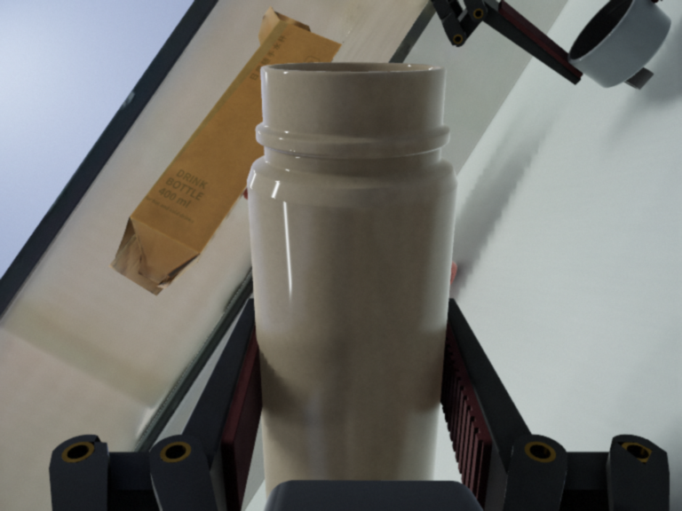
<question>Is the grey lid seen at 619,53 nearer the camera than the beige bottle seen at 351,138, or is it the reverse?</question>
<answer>beige bottle</answer>
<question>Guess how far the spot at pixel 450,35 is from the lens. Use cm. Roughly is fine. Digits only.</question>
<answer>36</answer>
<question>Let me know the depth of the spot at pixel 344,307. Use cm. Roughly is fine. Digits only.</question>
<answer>14</answer>
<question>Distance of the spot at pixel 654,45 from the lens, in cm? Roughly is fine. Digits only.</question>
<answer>33</answer>
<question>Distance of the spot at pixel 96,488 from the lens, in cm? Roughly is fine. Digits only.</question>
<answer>10</answer>
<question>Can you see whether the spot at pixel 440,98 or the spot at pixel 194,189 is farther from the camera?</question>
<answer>spot at pixel 194,189</answer>
